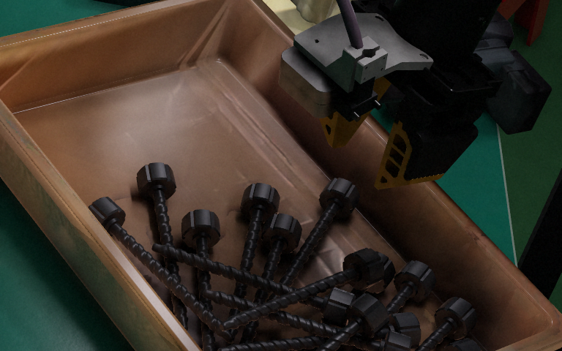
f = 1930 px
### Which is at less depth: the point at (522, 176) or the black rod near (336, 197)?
the black rod near (336, 197)

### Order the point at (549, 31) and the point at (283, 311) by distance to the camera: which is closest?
the point at (283, 311)

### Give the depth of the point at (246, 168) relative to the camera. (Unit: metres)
1.39 m

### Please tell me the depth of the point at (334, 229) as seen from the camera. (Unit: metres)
1.36 m

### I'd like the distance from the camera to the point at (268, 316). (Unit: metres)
1.25 m

